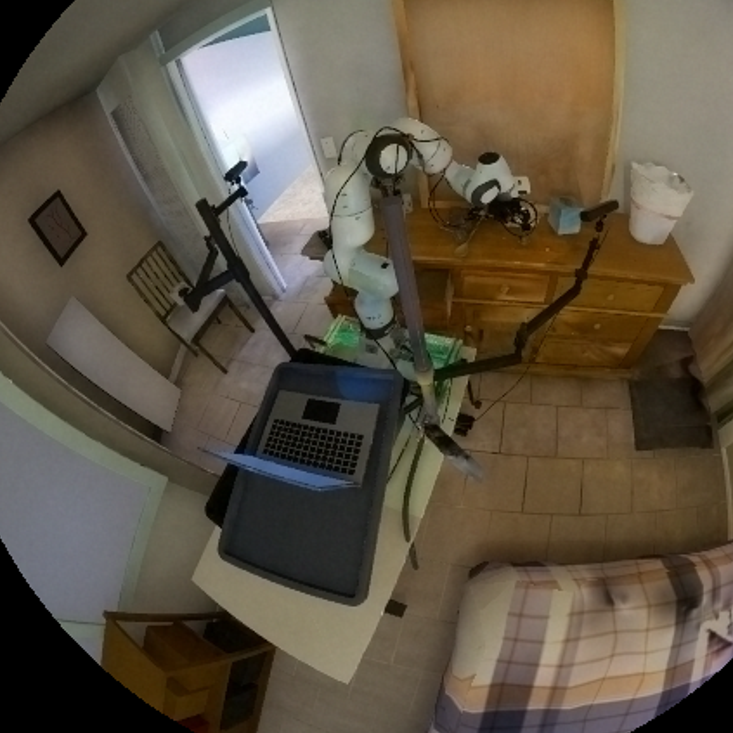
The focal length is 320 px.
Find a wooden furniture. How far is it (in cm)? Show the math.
Pixel: (470, 283)
Endpoints: (461, 282), (547, 288)
Span in the image = √((547 − 461)² + (288 − 282)²) = 86 px
Physical span ≈ 38.7 cm
Depth = focal length × physical span / span in the image = 320 × 38.7 / 86 = 144.0 cm
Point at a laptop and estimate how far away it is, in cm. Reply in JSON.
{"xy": [307, 456], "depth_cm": 71.4}
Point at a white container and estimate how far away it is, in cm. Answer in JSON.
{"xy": [652, 198], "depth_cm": 98.4}
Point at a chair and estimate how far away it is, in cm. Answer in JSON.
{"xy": [215, 305], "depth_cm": 196.8}
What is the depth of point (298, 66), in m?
1.114
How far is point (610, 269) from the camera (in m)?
1.105
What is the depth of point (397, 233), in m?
0.424
